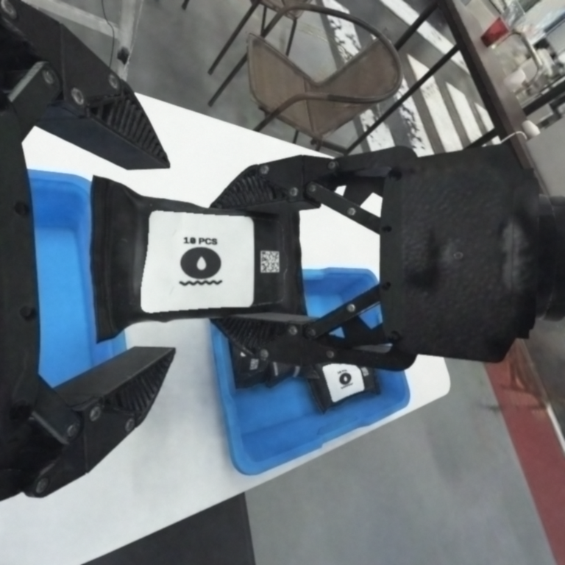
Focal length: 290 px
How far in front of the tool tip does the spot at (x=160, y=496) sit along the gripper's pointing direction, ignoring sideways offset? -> 104 millimeters
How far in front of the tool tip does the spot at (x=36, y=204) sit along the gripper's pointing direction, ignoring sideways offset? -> 105 millimeters
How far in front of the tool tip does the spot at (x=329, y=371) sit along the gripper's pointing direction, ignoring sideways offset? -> 266 millimeters
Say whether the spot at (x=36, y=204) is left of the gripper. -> yes
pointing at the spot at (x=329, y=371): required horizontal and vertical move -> right: 120 millimeters; down: 175 millimeters
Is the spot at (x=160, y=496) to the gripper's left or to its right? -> left
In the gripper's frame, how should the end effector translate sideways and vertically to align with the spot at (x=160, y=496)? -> left: 74 millimeters; down: 261 millimeters
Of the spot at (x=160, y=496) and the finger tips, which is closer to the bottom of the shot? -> the spot at (x=160, y=496)
